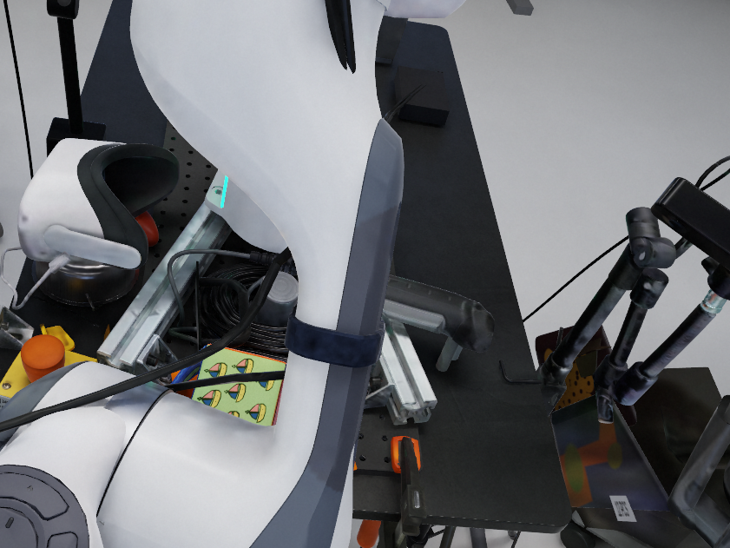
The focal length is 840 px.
(1) Going by depth from the camera, is pixel x=230, y=302 the nearer one relative to the black clamp at x=413, y=512? Answer yes or no.
Solution: No.
(2) Compute the depth of pixel x=57, y=344 in camera coordinates. Give it in cm. No need to be exact.
Solution: 75 cm.
(3) Tell me whether pixel x=496, y=293 is closer to the camera than pixel x=81, y=191. Answer yes or no.
Solution: No.
